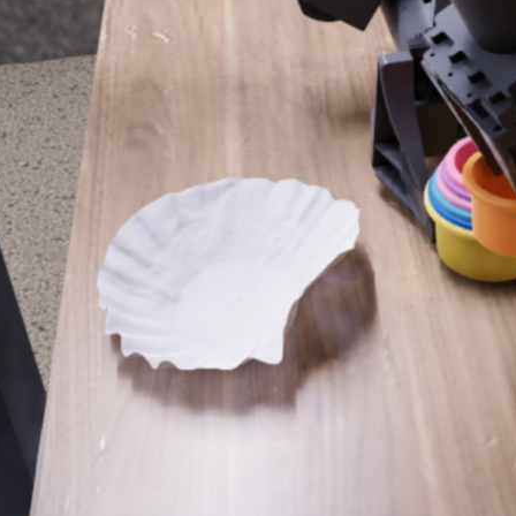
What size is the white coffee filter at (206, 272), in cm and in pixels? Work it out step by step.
Real span: about 13.8 cm
Endpoints: (99, 271), (321, 275)
Span in the image = sqrt((321 - 99)^2 + (275 - 271)^2) = 222 px
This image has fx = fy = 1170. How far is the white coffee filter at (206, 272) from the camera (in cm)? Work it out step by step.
Depth = focal length * real span / span in the image = 1170 * 13.8 / 222 = 72.7 cm
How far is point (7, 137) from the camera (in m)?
2.460
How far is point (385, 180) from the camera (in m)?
0.801
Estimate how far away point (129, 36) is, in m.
1.009
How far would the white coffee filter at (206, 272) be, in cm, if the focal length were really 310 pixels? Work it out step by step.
Depth = focal length * real span / span in the image = 310 * 13.8 / 222 = 19.3 cm
